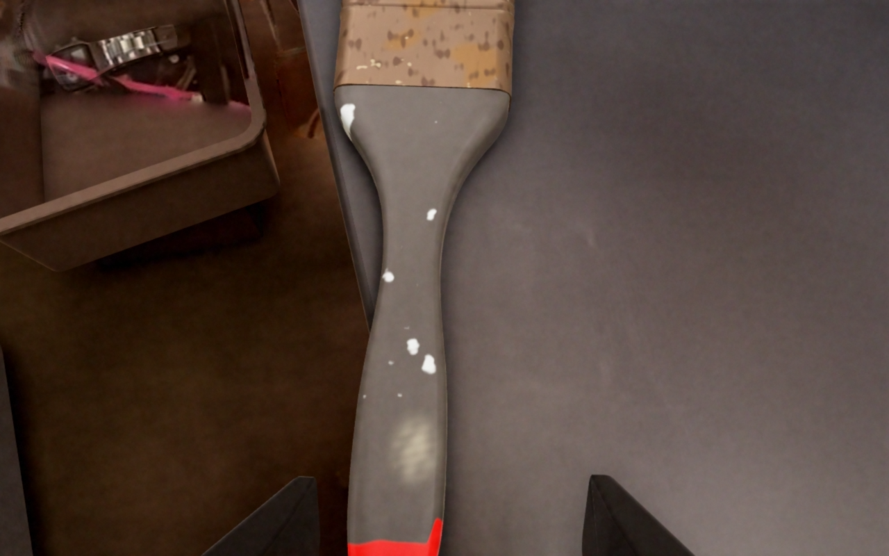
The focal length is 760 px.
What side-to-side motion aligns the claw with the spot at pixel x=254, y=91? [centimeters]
left 14.3 centimeters

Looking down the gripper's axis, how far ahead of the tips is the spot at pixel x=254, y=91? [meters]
0.411 meters

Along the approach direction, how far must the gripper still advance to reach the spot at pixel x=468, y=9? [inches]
3.6 inches

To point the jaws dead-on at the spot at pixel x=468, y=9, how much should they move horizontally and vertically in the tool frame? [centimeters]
right 0.1 centimeters, up 6.3 centimeters

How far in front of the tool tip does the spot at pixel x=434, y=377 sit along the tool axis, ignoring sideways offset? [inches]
1.4 inches

